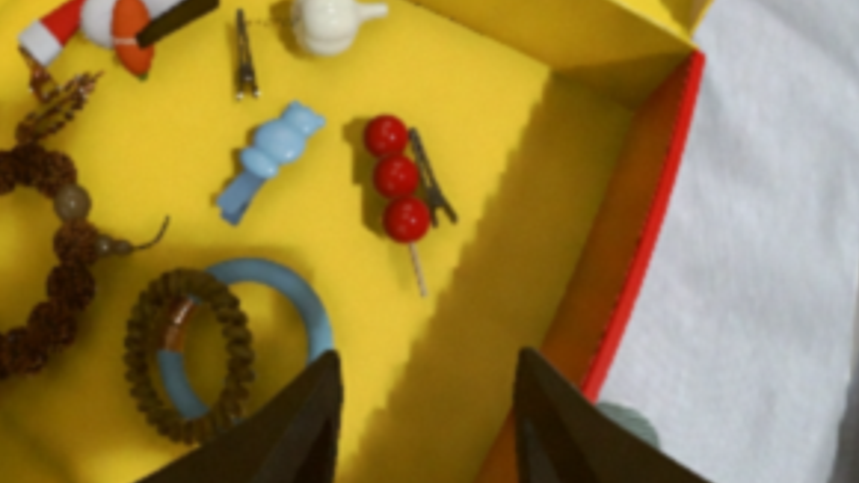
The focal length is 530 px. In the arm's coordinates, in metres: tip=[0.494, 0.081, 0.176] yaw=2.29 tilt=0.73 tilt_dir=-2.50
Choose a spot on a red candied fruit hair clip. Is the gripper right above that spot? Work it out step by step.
Red candied fruit hair clip: at (392, 143)
Where the gripper would land: (413, 363)
Gap right in the image ~ -0.011 m
Gap up in the image ~ 0.079 m
Image right, in the arm's axes = (cos(yaw), sin(yaw)) = (cos(2.29), sin(2.29)) = (-0.659, 0.752)
Image up, in the arm's axes = (-sin(yaw), cos(yaw)) = (-0.752, -0.659)
Move = gap right * image right + gap up * image up = -0.011 * (-0.659, 0.752) + 0.079 * (-0.752, -0.659) = (-0.052, -0.060) m
New position = tip + move = (0.494, 0.081) + (-0.052, -0.060) = (0.442, 0.021) m
Length of the move = sqrt((-0.052)**2 + (-0.060)**2) = 0.079 m
Lined up (within 0.02 m)? 0.079 >= 0.02, so no
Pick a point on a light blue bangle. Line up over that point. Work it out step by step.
Light blue bangle: at (250, 271)
Where the gripper would land: (413, 363)
Gap right in the image ~ -0.060 m
Gap up in the image ~ 0.030 m
Image right, in the arm's axes = (cos(yaw), sin(yaw)) = (cos(2.29), sin(2.29)) = (-0.659, 0.752)
Image up, in the arm's axes = (-sin(yaw), cos(yaw)) = (-0.752, -0.659)
Move = gap right * image right + gap up * image up = -0.060 * (-0.659, 0.752) + 0.030 * (-0.752, -0.659) = (0.017, -0.065) m
New position = tip + move = (0.494, 0.081) + (0.017, -0.065) = (0.511, 0.016) m
Length of the move = sqrt(0.017**2 + (-0.065)**2) = 0.067 m
Already lined up (within 0.02 m)? 0.067 >= 0.02, so no
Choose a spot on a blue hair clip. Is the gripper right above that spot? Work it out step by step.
Blue hair clip: at (268, 140)
Where the gripper would land: (413, 363)
Gap right in the image ~ -0.059 m
Gap up in the image ~ 0.080 m
Image right, in the arm's axes = (cos(yaw), sin(yaw)) = (cos(2.29), sin(2.29)) = (-0.659, 0.752)
Image up, in the arm's axes = (-sin(yaw), cos(yaw)) = (-0.752, -0.659)
Move = gap right * image right + gap up * image up = -0.059 * (-0.659, 0.752) + 0.080 * (-0.752, -0.659) = (-0.021, -0.097) m
New position = tip + move = (0.494, 0.081) + (-0.021, -0.097) = (0.473, -0.016) m
Length of the move = sqrt((-0.021)**2 + (-0.097)**2) = 0.099 m
Lined up (within 0.02 m)? 0.099 >= 0.02, so no
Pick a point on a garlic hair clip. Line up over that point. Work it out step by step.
Garlic hair clip: at (327, 4)
Where the gripper would land: (413, 363)
Gap right in the image ~ -0.039 m
Gap up in the image ~ 0.133 m
Image right, in the arm's axes = (cos(yaw), sin(yaw)) = (cos(2.29), sin(2.29)) = (-0.659, 0.752)
Image up, in the arm's axes = (-sin(yaw), cos(yaw)) = (-0.752, -0.659)
Move = gap right * image right + gap up * image up = -0.039 * (-0.659, 0.752) + 0.133 * (-0.752, -0.659) = (-0.074, -0.117) m
New position = tip + move = (0.494, 0.081) + (-0.074, -0.117) = (0.420, -0.036) m
Length of the move = sqrt((-0.074)**2 + (-0.117)**2) = 0.138 m
Already lined up (within 0.02 m)? 0.138 >= 0.02, so no
